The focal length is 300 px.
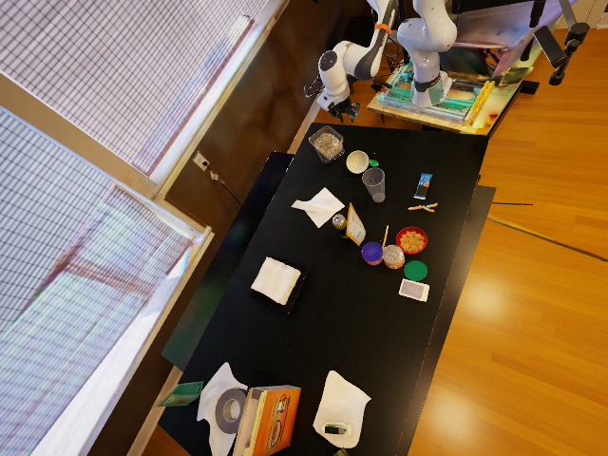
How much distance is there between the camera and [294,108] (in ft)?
8.683

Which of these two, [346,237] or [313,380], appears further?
[346,237]

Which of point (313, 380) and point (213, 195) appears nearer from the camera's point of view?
point (313, 380)

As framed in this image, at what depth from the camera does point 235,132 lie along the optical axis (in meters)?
2.119

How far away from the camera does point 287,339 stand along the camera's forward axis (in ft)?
4.217

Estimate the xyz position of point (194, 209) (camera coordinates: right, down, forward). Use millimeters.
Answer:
(-727, -123, 1978)

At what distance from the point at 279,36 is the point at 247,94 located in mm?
564

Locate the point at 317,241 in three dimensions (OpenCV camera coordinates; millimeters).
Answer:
(67, 67, 1443)

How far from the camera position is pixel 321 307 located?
129.4 cm

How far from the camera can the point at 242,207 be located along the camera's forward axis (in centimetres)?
212.3

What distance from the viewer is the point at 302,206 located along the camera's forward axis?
4.994 ft

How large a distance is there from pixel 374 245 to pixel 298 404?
0.696 m

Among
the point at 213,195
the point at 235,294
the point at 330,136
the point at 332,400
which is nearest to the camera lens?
the point at 332,400

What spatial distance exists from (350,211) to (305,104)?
1.871 m

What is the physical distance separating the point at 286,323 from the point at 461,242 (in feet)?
3.051

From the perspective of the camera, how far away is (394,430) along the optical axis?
101.5 cm

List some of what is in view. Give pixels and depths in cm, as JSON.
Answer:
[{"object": "bowl", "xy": [351, 161], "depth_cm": 153.7}, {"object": "white napkin", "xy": [352, 405], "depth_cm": 108.7}, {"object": "orange box", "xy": [278, 416], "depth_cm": 101.8}]

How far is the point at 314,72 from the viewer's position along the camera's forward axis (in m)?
2.773
